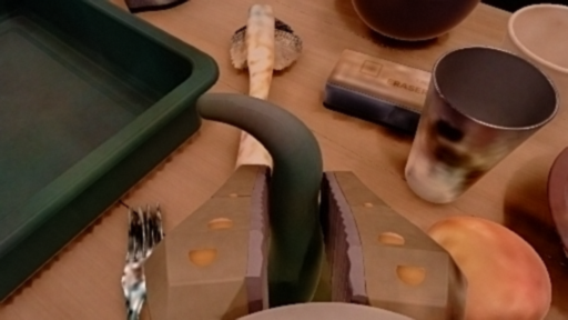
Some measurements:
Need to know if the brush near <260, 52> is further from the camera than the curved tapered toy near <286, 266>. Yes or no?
Yes.

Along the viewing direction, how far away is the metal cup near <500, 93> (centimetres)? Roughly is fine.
25 cm.

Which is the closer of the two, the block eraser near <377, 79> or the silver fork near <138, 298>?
The silver fork.

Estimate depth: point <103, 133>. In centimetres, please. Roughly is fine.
32 cm.

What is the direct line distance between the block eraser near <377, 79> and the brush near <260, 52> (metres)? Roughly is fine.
0.11 m.

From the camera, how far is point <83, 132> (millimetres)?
323 mm.

